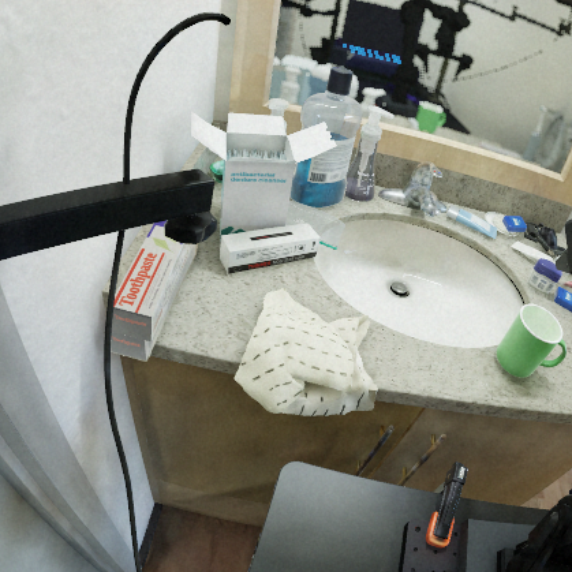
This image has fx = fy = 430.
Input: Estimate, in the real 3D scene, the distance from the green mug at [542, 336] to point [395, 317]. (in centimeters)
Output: ~30.6 centimetres.
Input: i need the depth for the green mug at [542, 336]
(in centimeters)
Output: ~58.4 centimetres.
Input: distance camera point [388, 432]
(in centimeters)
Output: ~59.3 centimetres.
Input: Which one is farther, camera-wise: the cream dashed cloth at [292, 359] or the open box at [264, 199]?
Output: The open box.
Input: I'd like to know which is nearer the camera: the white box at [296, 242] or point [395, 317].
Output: The white box at [296, 242].
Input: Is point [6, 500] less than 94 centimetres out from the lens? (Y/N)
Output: Y.
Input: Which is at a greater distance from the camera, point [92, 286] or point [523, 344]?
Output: Point [523, 344].
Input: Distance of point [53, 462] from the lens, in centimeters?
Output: ~40.3 centimetres.
